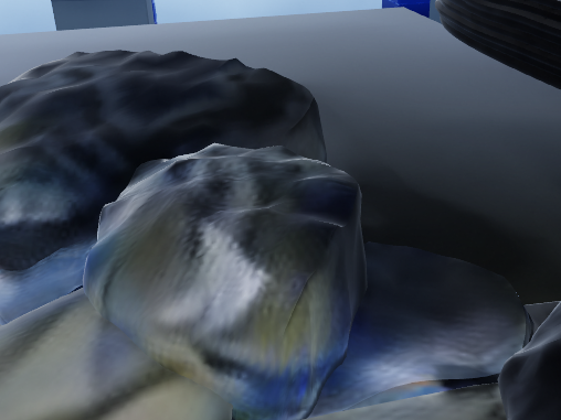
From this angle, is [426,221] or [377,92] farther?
[377,92]

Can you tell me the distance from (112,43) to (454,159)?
82.7 centimetres

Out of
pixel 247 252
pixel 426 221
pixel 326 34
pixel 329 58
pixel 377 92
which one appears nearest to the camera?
pixel 247 252

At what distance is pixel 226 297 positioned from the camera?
0.258 meters

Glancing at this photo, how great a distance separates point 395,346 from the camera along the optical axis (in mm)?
321

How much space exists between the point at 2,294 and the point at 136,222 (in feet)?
0.342

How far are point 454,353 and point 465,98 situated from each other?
57.6 centimetres

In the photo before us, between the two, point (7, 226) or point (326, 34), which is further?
point (326, 34)

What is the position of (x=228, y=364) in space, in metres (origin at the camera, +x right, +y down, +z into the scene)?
(-0.021, 0.063, 0.251)

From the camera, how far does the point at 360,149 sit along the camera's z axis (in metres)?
0.673

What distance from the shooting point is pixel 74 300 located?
323mm

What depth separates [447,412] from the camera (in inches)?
9.47

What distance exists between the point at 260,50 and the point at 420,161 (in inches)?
22.42

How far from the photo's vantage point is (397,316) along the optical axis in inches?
13.49

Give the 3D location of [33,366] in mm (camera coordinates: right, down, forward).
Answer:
(-111, 70, 277)

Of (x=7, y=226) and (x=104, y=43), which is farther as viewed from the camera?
(x=104, y=43)

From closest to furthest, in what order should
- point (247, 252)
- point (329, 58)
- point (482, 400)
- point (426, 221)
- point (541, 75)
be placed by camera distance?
point (482, 400) → point (247, 252) → point (541, 75) → point (426, 221) → point (329, 58)

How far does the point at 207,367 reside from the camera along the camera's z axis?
258 millimetres

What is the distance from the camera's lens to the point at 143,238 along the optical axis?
311mm

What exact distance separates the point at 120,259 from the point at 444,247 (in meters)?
0.272

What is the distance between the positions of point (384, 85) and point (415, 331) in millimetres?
614

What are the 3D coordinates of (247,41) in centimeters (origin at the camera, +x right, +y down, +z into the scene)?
(-6.3, -32.9, 119.1)

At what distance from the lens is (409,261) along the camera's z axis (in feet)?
1.262
